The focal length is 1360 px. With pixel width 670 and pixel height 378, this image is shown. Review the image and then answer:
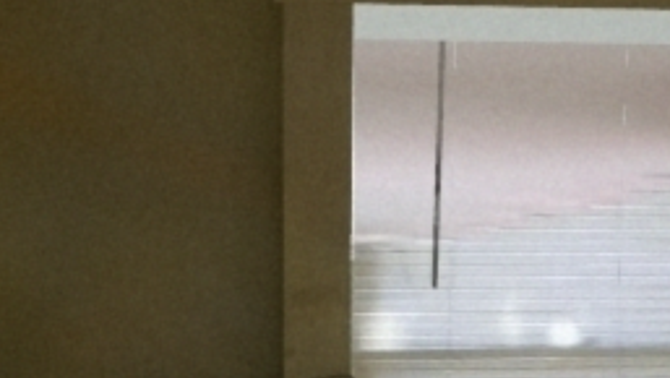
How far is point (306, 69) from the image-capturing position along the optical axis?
2.306m

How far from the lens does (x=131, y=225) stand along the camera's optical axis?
7.711ft

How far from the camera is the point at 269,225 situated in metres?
2.361

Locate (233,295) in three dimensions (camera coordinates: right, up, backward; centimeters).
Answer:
(-17.4, -18.5, -237.7)

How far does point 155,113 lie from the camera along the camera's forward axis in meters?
2.324

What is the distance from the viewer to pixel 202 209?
2.352 metres

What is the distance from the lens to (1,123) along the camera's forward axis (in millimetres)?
2315

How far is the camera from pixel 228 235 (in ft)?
7.745

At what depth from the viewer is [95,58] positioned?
2.306 m

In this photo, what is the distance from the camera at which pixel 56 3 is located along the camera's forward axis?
2290mm

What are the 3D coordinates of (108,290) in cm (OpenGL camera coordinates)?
(-38.4, -17.4, -236.5)
